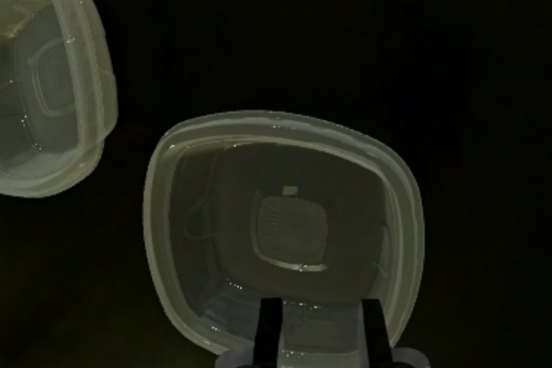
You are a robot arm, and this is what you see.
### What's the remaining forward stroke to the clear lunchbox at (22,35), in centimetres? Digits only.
19.5

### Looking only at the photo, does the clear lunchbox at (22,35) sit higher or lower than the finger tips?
higher

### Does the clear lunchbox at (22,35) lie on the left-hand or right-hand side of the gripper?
left

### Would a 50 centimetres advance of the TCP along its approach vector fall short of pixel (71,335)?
no

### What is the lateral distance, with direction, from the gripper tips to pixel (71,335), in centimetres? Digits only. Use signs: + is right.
-28.4

